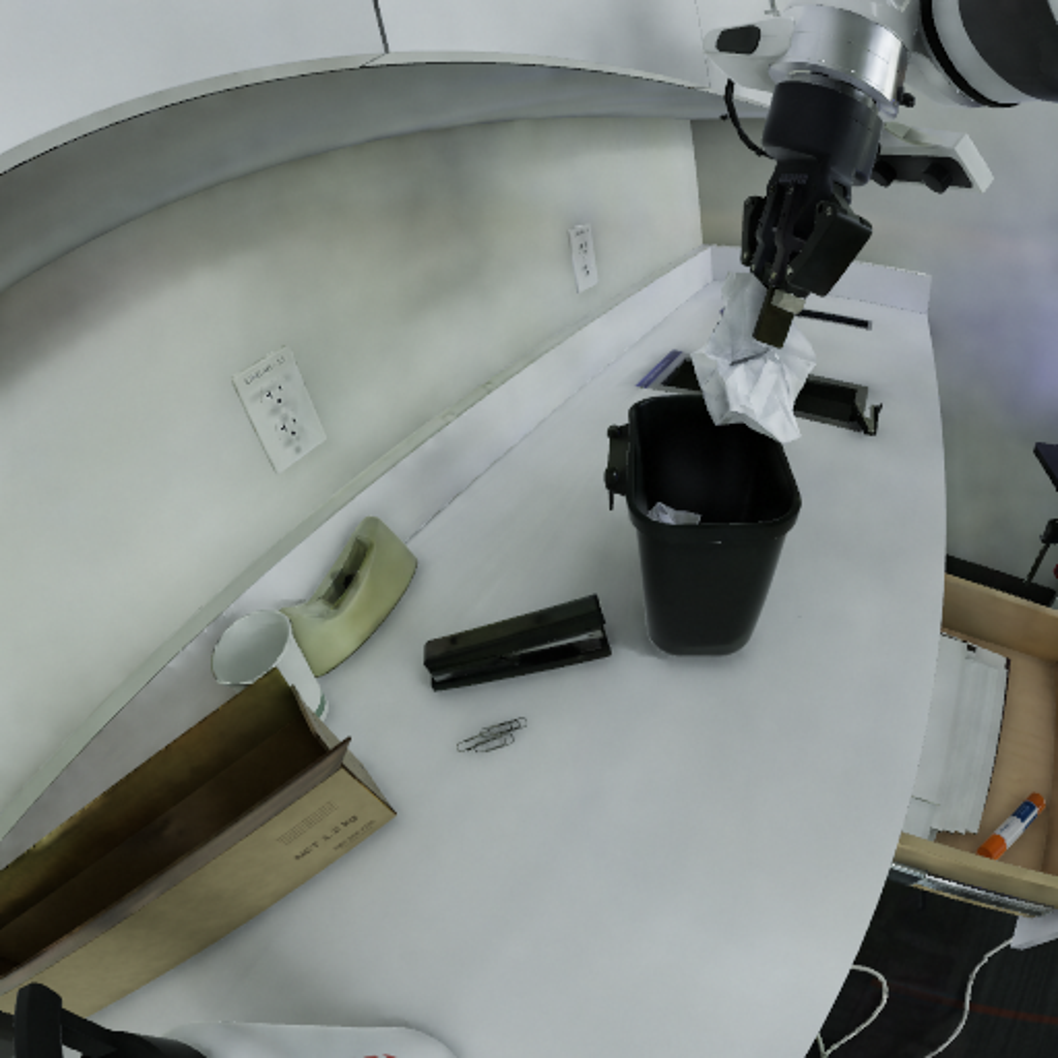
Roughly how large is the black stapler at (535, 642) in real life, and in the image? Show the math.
Actual size ≈ 15.8 cm
Edges: (429, 673), (602, 624)
Size in pixels = sqrt((602 - 429)^2 + (673 - 624)^2) = 180 px
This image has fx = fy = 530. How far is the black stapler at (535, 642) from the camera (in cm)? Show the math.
Distance from the camera = focal length * actual size / size in pixels = 530 * 15.8 / 180 = 46.5 cm
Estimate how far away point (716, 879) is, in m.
0.297
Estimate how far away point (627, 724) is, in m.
0.410
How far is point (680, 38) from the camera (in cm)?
32.1
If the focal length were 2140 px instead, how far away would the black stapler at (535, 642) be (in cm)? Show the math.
Distance from the camera = focal length * actual size / size in pixels = 2140 * 15.8 / 180 = 187.8 cm
